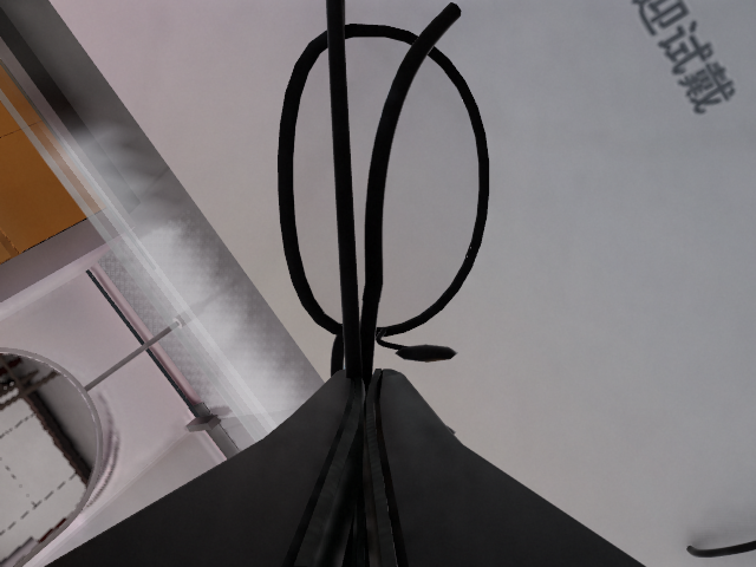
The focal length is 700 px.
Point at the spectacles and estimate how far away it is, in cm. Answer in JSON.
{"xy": [379, 197], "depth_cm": 9.9}
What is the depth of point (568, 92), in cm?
18.2
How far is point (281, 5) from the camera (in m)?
0.222
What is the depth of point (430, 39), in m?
0.104
